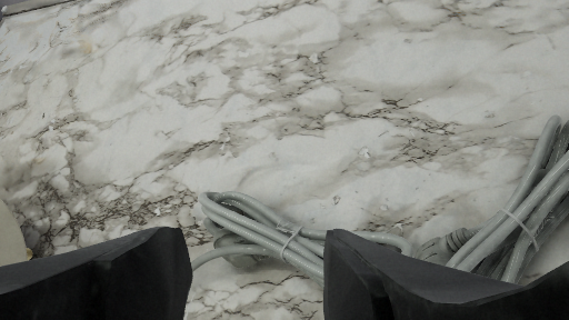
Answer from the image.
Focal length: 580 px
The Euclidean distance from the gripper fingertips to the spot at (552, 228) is 12 in.
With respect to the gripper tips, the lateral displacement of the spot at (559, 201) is 7 in to the right.
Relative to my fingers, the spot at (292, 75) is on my right.
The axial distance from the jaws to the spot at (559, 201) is 7 in.
